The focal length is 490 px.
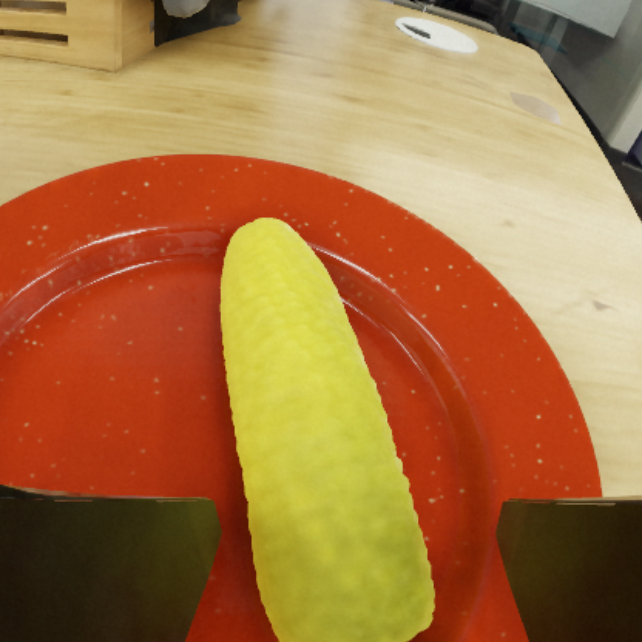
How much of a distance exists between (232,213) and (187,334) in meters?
0.054

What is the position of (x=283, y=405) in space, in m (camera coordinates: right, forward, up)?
(-0.009, 0.118, -0.021)

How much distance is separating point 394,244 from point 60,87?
251 mm

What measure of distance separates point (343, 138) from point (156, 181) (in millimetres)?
126

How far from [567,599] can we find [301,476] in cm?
6.3

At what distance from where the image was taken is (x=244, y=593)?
123 millimetres

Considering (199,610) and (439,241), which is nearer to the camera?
(199,610)

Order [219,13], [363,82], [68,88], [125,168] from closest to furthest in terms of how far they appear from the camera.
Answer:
[125,168] < [68,88] < [363,82] < [219,13]

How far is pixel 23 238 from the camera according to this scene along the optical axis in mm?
164

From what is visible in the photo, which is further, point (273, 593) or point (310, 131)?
point (310, 131)

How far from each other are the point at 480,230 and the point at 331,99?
140mm

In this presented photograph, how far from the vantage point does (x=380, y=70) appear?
349mm

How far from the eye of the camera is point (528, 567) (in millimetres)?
79

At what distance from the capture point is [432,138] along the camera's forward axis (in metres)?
0.294

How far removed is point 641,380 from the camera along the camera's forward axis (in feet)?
0.654

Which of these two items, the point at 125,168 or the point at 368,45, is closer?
the point at 125,168

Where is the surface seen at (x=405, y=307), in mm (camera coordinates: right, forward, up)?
(32, 183, 5)

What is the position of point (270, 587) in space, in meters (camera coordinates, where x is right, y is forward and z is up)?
(-0.012, 0.098, -0.059)

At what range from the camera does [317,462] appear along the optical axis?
0.108 meters

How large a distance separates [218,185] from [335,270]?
0.062 metres

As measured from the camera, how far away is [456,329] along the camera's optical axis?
0.176 meters

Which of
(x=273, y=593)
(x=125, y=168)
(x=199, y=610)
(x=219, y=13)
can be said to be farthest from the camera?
(x=219, y=13)

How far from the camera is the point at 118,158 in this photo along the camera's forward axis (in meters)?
0.230
